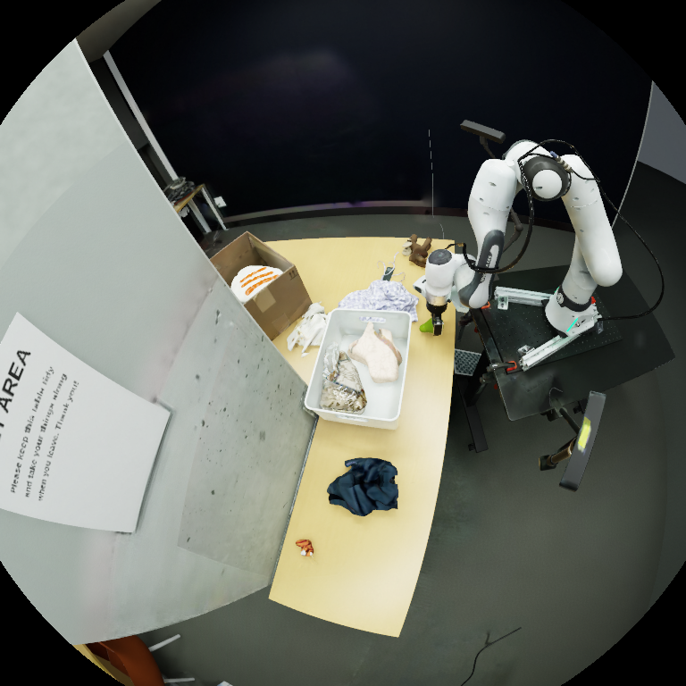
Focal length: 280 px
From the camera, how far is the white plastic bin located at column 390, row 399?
954 mm
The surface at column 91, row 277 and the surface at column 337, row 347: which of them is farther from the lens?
the surface at column 337, row 347
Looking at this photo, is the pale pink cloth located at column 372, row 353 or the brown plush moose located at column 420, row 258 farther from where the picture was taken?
the brown plush moose
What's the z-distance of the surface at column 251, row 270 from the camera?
1181 mm
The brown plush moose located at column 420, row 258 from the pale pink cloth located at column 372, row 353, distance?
526 mm
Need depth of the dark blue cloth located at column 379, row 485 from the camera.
703 mm
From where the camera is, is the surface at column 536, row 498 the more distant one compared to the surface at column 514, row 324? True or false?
true
